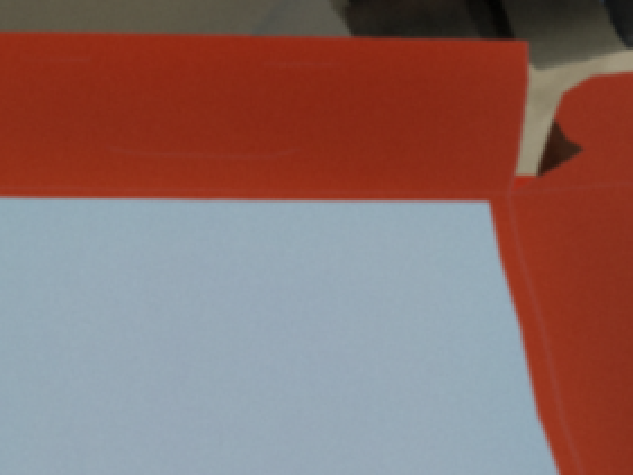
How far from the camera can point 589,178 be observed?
2.479 ft

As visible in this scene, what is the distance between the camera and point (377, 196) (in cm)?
74.4

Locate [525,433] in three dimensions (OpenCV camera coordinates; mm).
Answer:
(38, 35, 664)

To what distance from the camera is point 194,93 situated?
780 mm

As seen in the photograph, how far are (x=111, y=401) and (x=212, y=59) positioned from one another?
0.145 meters

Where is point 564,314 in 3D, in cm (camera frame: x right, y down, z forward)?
(4.7, 1.5, 70.5)

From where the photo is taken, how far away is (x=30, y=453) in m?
0.650

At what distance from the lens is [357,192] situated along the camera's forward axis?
745 millimetres

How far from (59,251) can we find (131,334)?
0.114 ft

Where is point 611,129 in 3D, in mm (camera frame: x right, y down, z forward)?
(62, -23, 776)

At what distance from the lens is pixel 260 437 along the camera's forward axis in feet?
2.161

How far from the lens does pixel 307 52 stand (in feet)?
2.625

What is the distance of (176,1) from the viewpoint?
2.265m

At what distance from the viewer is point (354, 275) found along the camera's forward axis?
2.345 ft

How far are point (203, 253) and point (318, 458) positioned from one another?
0.258ft

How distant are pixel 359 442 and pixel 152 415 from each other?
0.038 metres

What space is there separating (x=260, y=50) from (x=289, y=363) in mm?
133
